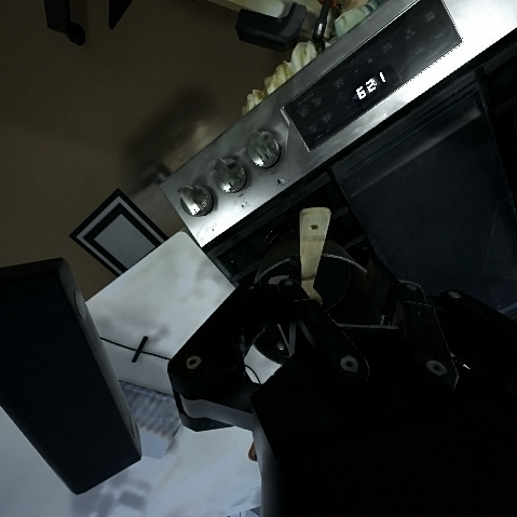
[request] Vertically, in the gripper's view, how far is the surface at 277,119 from the jaws' center line in cm?
[reply] I'd say 12.9 cm up.
[request] How much further along its pointing direction must the tool tip go to reach the level of the range knob at 196,207 in cm?
[reply] The range knob at 196,207 is 22.0 cm ahead.
[request] Does the range knob at 196,207 appear on the left or right relative to the tool tip?
[reply] Pretty sure it's left.
[request] How far ahead, along the approach direction, is the surface at 405,271 from the gripper fingers in cm?
[reply] Approx. 24.7 cm.
[request] With 60 cm more along my pointing direction, would I still be short of the surface at 422,71?
[reply] No
[request] Tell me the along-axis distance from the gripper's tips to the surface at 277,119. Answer in cm.
[reply] 28.0 cm or so.
